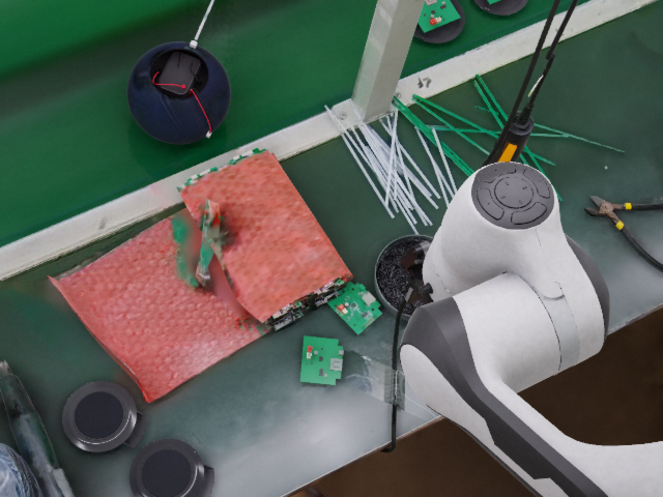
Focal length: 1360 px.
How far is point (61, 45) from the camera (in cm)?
183.7
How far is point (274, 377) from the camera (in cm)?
168.4
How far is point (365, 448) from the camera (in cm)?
166.2
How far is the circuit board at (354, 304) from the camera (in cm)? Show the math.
Real span: about 5.2 cm
Endpoints: (344, 293), (371, 322)
Apparent span = sqrt((371 - 344)^2 + (322 - 293)^2) = 40 px
Distance from the camera = focal length * real span / apparent span = 1360 * 5.2 / 40 = 176.8 cm
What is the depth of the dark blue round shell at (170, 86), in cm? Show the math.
Real span: about 13.2 cm
Endpoints: (140, 58), (217, 128)
Apparent span = sqrt((217 - 140)^2 + (128 - 58)^2) = 104 px
Distance from the camera = focal length * real span / apparent span = 1360 * 13.2 / 104 = 172.6 cm
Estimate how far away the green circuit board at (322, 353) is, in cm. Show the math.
Real span: about 6.0 cm
Endpoints: (319, 383), (324, 337)
Apparent span = sqrt((324 - 319)^2 + (383 - 337)^2) = 46 px
Distance from the camera = focal length * real span / apparent span = 1360 * 6.0 / 46 = 177.4 cm
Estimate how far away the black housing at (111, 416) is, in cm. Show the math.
Real span: about 10.1 cm
Endpoints: (62, 416), (146, 416)
Apparent span = 146 - 62 = 84 px
Distance from the camera = focal length * real span / apparent span = 1360 * 10.1 / 84 = 163.5 cm
